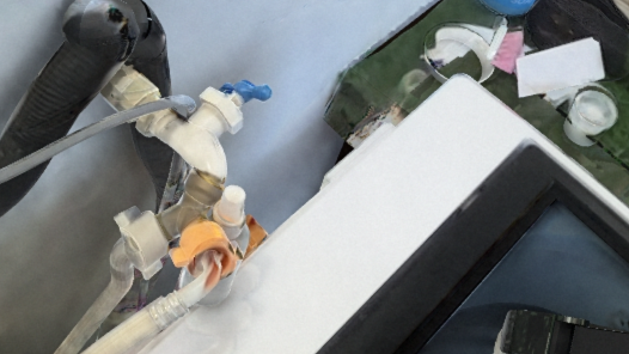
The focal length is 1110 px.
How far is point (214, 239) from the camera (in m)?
0.75
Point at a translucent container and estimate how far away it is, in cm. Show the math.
Pixel: (598, 118)
Opposite edges: (578, 144), (603, 94)
Span in pixels = √((603 − 578)² + (144 − 94)²) = 56 px
Real span ≈ 7.4 cm
Distance = focal length × real span / span in pixels = 1110 × 7.4 / 56 = 146.7 cm
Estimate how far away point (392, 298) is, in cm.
90.2
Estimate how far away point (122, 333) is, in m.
0.72
